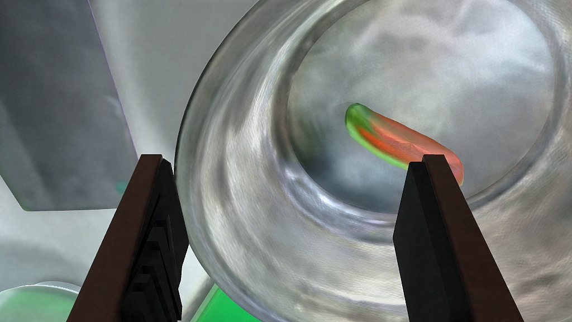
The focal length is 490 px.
1. Depth estimate for the point at (15, 115), please.
Around 27.2 cm.
2. Estimate how far from the lens the point at (456, 23) is.
Around 21.9 cm.
3. Find the depth of the point at (318, 297).
Around 25.7 cm.
4. Tell me the distance between the camera and the point at (525, 124).
Around 25.0 cm.
5. The point at (565, 56) is how far from the camera?
Around 22.6 cm.
6. Kindly provide the distance between the point at (525, 124) and the point at (456, 23).
Around 7.0 cm.
7. Camera-to-point at (413, 135) range?
Around 25.1 cm.
